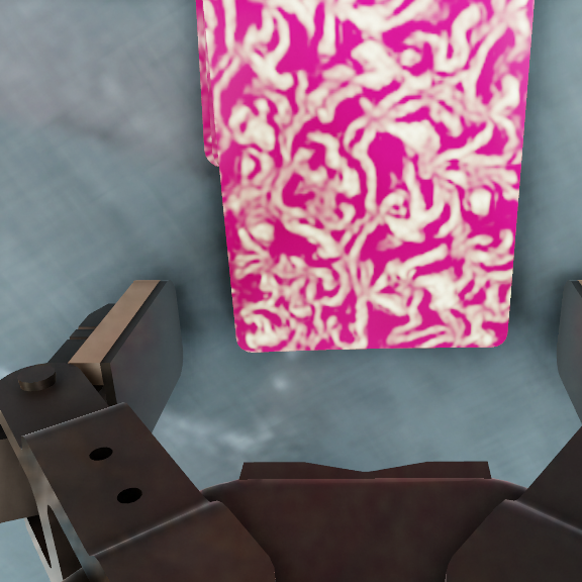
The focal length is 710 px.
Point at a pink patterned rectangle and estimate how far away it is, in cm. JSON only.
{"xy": [208, 139], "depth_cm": 13.5}
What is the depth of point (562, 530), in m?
0.066
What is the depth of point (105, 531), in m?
0.069
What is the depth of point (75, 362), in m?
0.111
